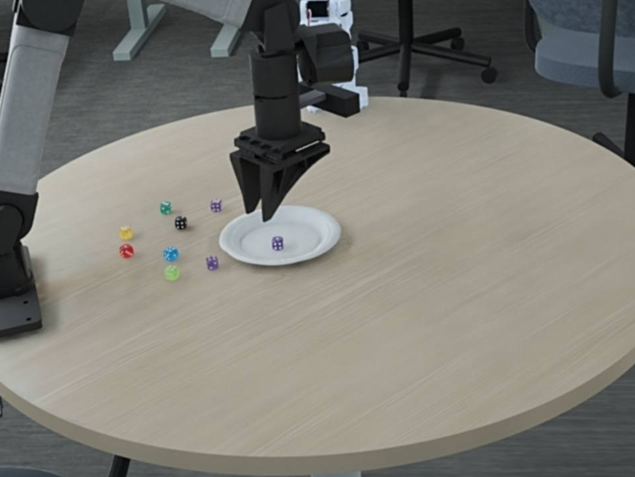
camera depth of the point at <146, 323>: 1.27m
camera depth of the white plate at <321, 231>: 1.42m
camera depth of the point at <442, 426>: 1.06m
camera depth of the point at <44, 207>: 1.56m
camera depth of the point at <503, 199>: 1.48m
